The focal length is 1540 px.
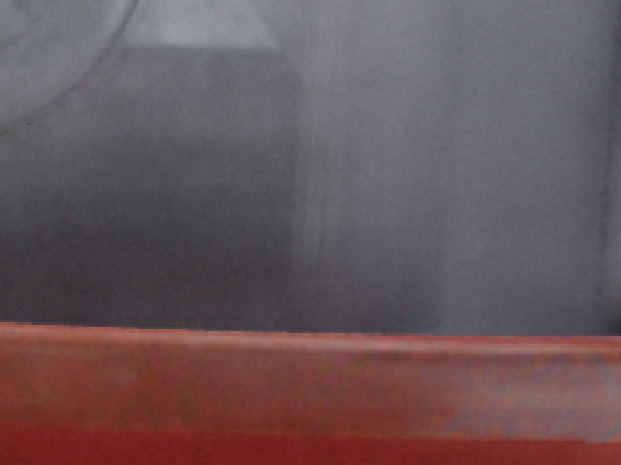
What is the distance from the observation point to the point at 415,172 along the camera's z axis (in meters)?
0.213

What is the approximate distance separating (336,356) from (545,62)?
0.060m

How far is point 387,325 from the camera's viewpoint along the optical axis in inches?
8.47

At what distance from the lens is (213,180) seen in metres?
0.216

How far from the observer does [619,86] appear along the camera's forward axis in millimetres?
163

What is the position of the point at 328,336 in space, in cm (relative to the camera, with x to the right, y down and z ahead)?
(0.2, 0.9, 13.8)

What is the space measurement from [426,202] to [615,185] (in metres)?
0.050

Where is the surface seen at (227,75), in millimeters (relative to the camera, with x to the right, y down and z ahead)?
(-12, -22, 215)

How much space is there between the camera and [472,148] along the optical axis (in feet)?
0.655

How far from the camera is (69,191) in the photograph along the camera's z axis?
0.694ft

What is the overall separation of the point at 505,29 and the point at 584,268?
0.038m

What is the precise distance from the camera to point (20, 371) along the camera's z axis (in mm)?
131

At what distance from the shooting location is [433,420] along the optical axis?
0.453 ft

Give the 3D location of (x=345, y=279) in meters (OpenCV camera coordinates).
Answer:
(0.005, 0.007, 0.218)

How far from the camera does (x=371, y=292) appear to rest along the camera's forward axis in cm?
21.6
